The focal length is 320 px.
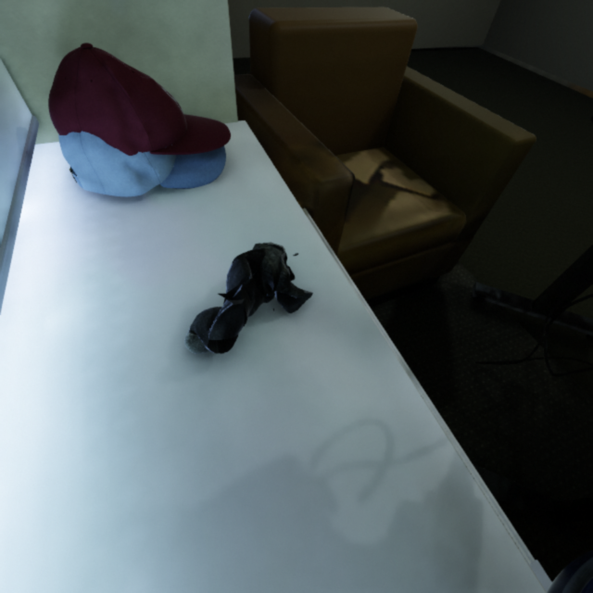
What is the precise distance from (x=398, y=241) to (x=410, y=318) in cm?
43.7

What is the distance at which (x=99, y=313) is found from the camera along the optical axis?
377 millimetres

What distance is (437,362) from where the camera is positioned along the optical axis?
122.8 cm

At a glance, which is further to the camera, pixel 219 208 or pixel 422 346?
pixel 422 346

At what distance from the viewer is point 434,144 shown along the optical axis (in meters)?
1.184

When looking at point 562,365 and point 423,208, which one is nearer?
point 423,208

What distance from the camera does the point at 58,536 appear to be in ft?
0.812

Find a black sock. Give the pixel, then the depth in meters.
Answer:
[263, 275], 0.362 meters

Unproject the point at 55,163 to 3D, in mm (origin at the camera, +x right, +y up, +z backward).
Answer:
(-426, 235, -567)

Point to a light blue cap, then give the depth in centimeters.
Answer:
[119, 173], 47.6 centimeters

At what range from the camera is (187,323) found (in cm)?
37.4

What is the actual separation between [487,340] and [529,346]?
0.169 metres

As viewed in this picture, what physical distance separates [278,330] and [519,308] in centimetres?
136.4

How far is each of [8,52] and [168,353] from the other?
563 millimetres

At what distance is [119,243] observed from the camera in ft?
1.481

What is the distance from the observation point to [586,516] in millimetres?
781

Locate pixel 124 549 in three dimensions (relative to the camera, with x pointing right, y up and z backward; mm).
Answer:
(-131, -193, -245)

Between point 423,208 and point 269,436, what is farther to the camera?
point 423,208

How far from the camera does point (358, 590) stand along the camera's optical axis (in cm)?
23.8
